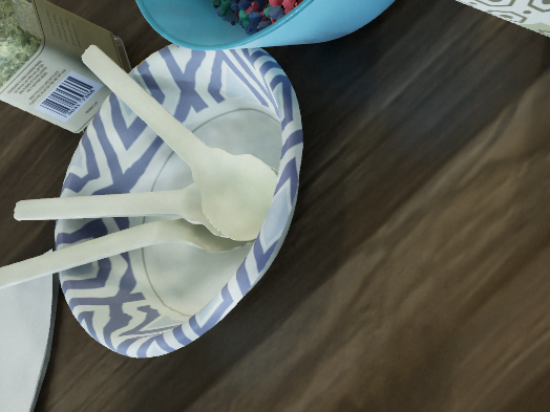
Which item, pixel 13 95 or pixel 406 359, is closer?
pixel 406 359

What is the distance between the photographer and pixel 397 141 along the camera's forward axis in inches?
46.00

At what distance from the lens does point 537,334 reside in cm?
107.2

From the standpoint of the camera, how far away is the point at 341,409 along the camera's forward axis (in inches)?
44.81

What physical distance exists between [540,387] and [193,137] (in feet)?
0.777

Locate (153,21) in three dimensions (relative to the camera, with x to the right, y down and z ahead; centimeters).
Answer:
(-5.5, -8.4, 121.0)

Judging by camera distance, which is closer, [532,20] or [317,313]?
[532,20]

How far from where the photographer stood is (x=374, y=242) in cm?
115.8

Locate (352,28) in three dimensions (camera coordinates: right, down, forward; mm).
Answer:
(35, -79, 1194)

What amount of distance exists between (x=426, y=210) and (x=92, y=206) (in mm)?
180

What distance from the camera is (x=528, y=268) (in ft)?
3.568

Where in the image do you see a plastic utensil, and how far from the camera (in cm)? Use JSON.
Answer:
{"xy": [99, 250], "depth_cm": 122.9}

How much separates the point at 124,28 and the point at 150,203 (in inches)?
5.69

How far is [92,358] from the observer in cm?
127.1

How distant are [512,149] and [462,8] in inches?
3.23

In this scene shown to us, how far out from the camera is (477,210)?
3.673 feet

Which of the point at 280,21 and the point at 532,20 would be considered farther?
the point at 280,21

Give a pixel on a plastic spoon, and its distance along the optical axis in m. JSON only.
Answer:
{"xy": [235, 212], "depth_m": 1.205}

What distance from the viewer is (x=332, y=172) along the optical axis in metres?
1.192
